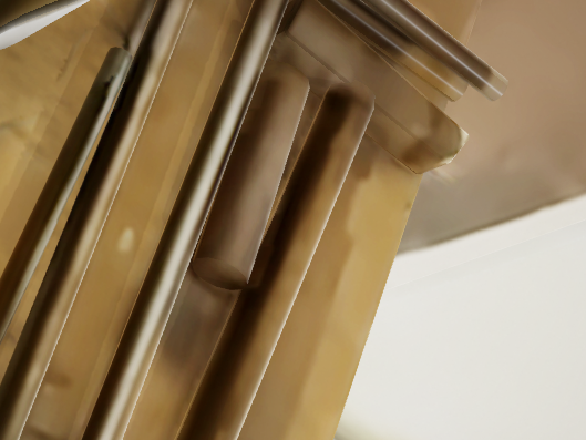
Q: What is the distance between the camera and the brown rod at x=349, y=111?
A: That's 61.3 cm.
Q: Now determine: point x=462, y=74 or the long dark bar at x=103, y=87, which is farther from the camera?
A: Looks like point x=462, y=74.
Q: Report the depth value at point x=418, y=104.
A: Around 63.6 cm.
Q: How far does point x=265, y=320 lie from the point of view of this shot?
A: I'd say 57.0 cm.
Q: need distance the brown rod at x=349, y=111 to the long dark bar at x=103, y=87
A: It's about 9.6 cm.
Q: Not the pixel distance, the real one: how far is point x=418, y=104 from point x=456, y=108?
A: Roughly 17.0 cm.
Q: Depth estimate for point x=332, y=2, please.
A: I'd estimate 63.8 cm.
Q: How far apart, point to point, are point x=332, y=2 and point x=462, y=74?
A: Somewhere around 6.0 cm.
